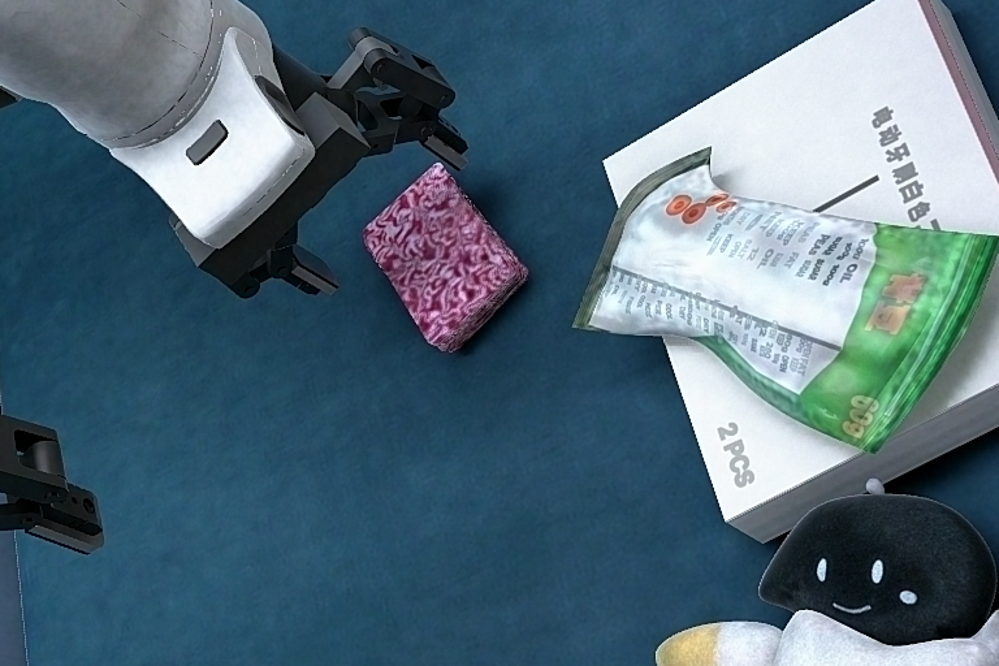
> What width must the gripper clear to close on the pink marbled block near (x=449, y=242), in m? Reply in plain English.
About 0.06 metres across.
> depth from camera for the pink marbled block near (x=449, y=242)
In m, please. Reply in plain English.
Around 1.23 metres.
